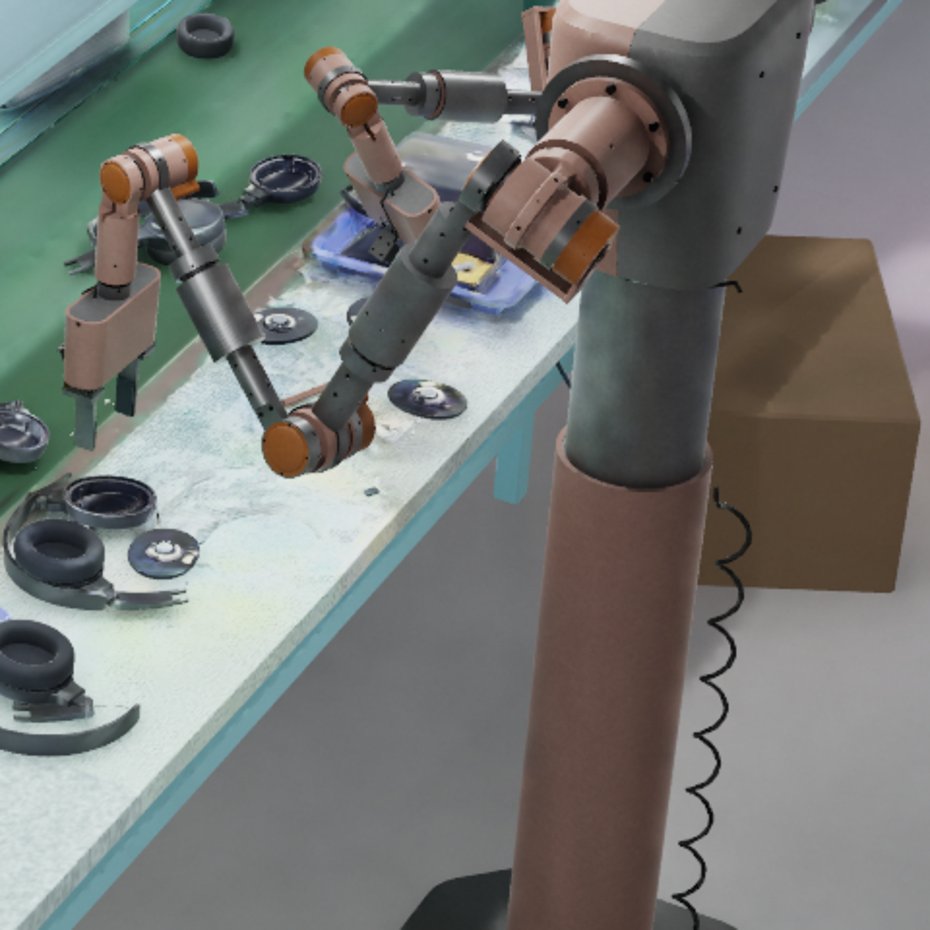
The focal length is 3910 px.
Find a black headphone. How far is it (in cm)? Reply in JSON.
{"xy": [45, 574], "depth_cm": 421.0}
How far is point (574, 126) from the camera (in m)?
3.915
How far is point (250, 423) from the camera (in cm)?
456.9
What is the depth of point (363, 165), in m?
4.563
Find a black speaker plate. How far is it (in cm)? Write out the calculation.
Position in the image: (429, 392)
Endpoints: (387, 391), (466, 407)
Apparent size = sqrt((466 - 387)^2 + (407 - 391)^2) = 81 px
Physical size: about 9.6 cm
Depth = focal length * physical size / apparent size = 3910 * 9.6 / 81 = 463.4 cm
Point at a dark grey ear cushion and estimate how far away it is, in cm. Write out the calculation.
Position in the image: (196, 28)
Endpoints: (176, 35), (234, 35)
Apparent size = 234 - 176 = 58 px
Physical size: about 8.0 cm
Depth = focal length * physical size / apparent size = 3910 * 8.0 / 58 = 539.3 cm
